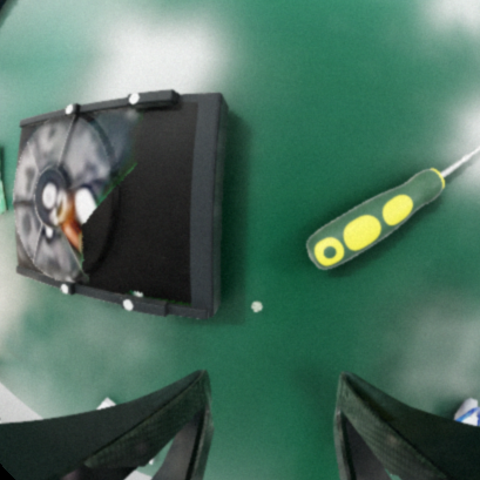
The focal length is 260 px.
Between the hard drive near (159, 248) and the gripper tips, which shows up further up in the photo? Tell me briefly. The hard drive near (159, 248) is further up in the photo.
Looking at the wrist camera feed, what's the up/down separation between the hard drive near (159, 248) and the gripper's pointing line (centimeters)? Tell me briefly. Nudge it 4.0 cm up.
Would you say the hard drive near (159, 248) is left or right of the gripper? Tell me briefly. Left, that's it.
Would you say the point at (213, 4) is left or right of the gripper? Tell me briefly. The answer is left.
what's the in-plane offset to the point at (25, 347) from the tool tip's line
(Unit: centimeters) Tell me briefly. Move 22.9 cm left and 7.1 cm down to align with the point at (25, 347).
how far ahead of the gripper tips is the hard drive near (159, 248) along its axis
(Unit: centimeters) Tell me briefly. 3.8 cm more.
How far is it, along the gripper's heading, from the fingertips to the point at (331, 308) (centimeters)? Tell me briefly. About 5.8 cm, forward only.
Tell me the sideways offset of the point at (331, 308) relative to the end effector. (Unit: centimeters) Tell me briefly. Maybe 3.0 cm right.
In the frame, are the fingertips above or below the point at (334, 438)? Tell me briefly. The fingertips appear above the point at (334, 438) in the frame.
